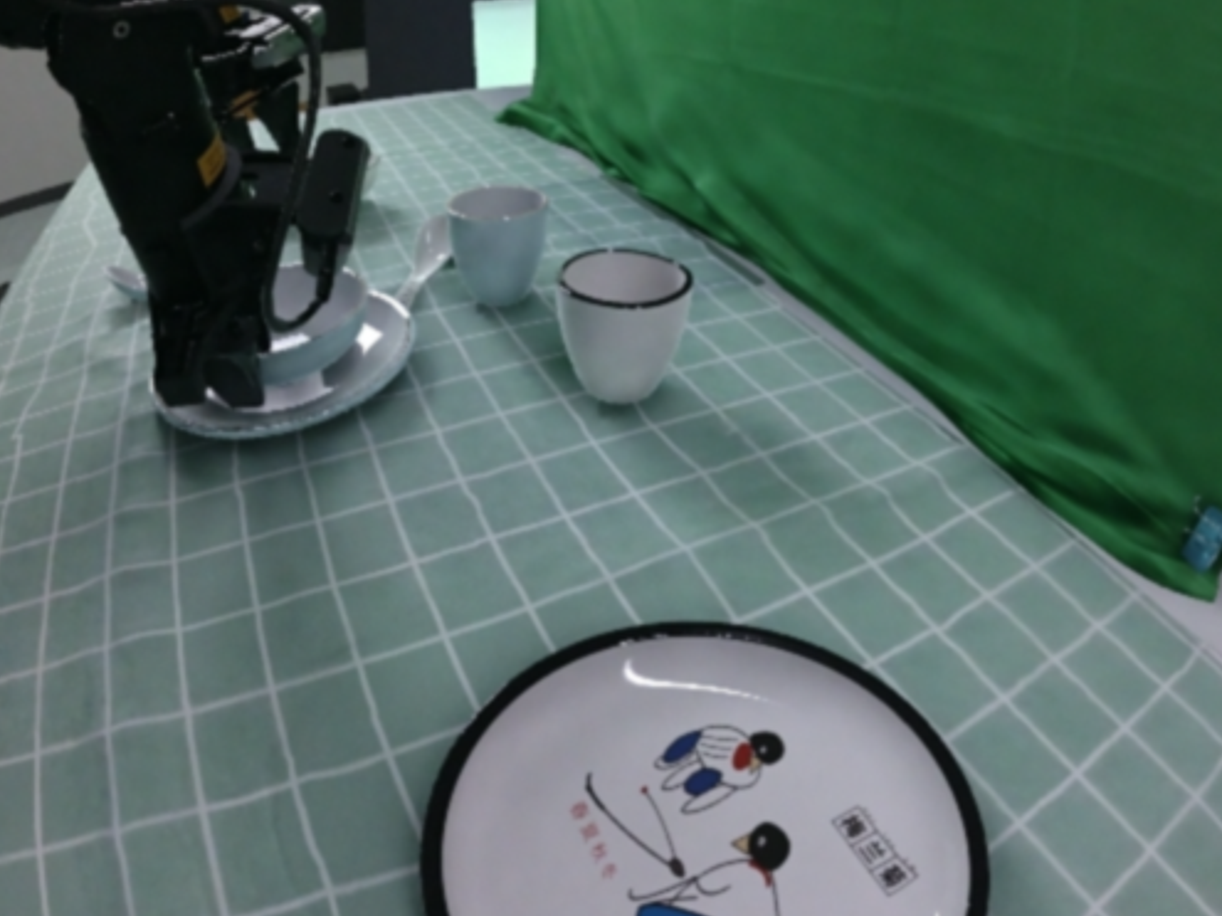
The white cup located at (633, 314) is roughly 3 in across.
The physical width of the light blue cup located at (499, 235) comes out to 3 in.
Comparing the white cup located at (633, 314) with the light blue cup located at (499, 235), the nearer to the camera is the white cup.
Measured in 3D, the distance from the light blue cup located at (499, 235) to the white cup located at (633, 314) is 6 in.
